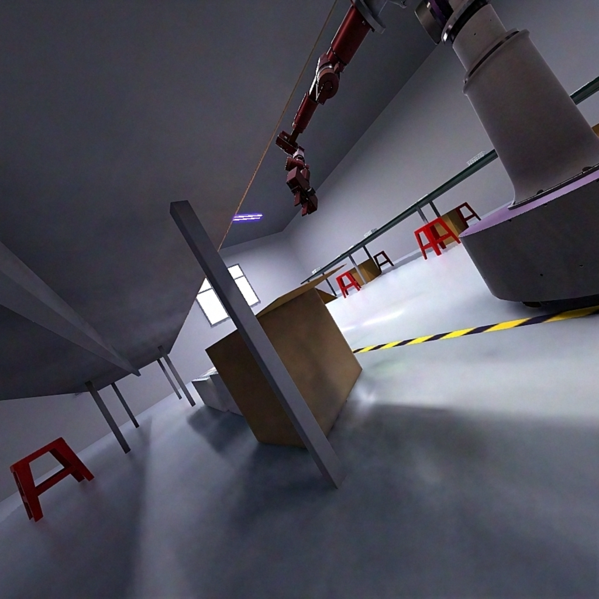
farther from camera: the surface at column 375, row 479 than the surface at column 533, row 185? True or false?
false
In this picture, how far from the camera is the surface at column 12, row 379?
0.977 meters
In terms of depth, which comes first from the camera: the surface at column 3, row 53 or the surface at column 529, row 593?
the surface at column 3, row 53
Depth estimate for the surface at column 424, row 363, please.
0.770 meters
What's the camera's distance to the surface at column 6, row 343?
0.677 meters
